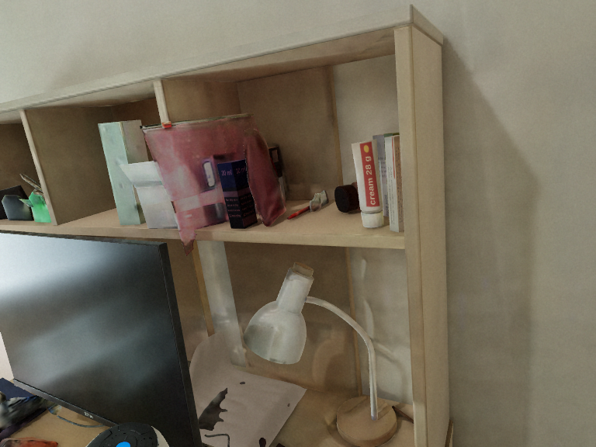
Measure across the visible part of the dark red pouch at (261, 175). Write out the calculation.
True size ≈ 15.3 cm
Edges: (246, 129), (275, 219)
Size in pixels = √((275 - 246)² + (219 - 129)²) = 95 px
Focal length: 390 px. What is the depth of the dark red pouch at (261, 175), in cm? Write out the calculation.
Distance = focal length × true size / size in pixels = 390 × 15.3 / 95 = 62.8 cm
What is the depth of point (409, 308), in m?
0.539
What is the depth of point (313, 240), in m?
0.578
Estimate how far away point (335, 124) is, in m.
0.748
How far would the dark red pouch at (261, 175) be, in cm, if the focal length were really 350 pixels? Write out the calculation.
Distance = focal length × true size / size in pixels = 350 × 15.3 / 95 = 56.4 cm
